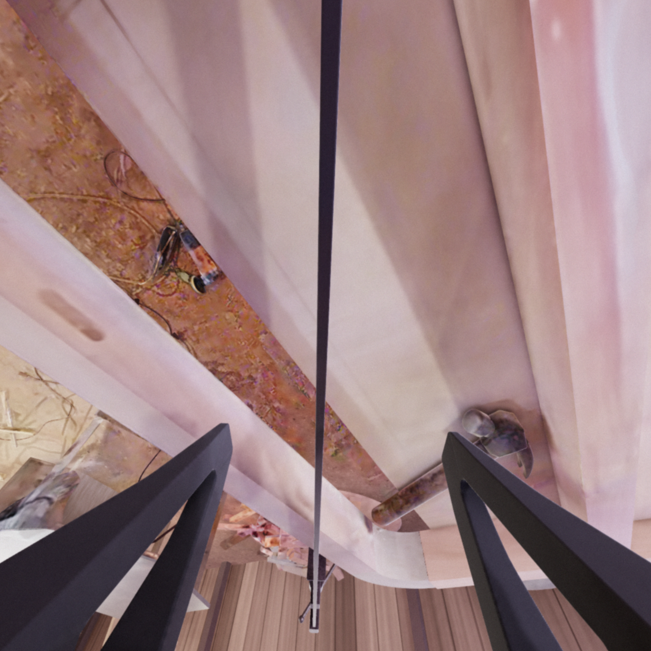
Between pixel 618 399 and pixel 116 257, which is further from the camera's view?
pixel 116 257

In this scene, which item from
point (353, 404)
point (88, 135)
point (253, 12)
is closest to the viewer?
point (253, 12)

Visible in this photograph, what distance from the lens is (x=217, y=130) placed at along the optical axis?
0.198 metres

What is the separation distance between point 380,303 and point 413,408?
0.545 ft

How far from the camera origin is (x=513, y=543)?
0.498 meters

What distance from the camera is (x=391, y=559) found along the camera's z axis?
54.6 cm

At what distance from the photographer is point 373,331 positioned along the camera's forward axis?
294mm

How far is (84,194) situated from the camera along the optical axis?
1.047m

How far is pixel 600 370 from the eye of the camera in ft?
0.713

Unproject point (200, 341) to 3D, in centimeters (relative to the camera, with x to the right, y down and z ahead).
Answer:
(-63.1, 7.8, 144.1)

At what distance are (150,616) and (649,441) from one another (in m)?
0.499

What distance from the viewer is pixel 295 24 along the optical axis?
0.542 ft

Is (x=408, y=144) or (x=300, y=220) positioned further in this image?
(x=300, y=220)

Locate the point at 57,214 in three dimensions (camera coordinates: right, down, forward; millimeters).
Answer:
(-1035, -432, 1094)

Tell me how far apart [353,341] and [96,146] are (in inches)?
47.64

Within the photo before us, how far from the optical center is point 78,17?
0.167 meters

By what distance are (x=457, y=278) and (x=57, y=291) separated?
334 mm
